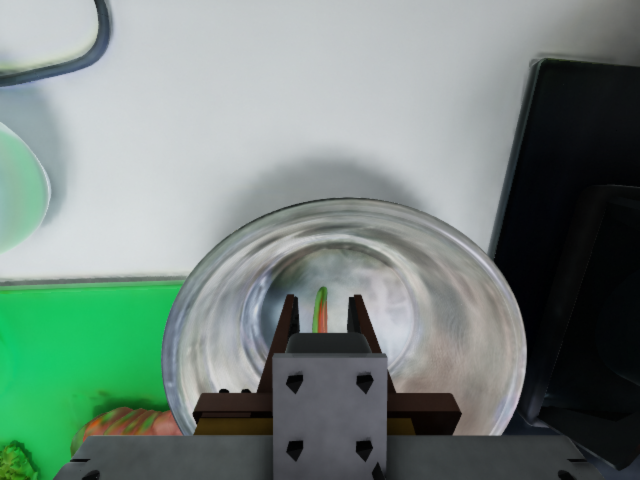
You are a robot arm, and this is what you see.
Operator: Could you estimate how far the meat slice located at (x=118, y=426) is from the camera?
A) 52 mm
B) 106 mm
C) 218 mm
Robot: C
Operator: The meat slice located at (x=118, y=426) and the black cord located at (x=5, y=79): distance?
A) 294 mm
B) 153 mm
Robot: A
Operator: How far is the surface at (x=302, y=222) from where the picture was taken?
A) 68 mm
B) 131 mm
C) 36 mm
Robot: B
Operator: How far away from the viewer does the black cord located at (x=5, y=79) sit?
A) 110 mm
B) 181 mm
Robot: B
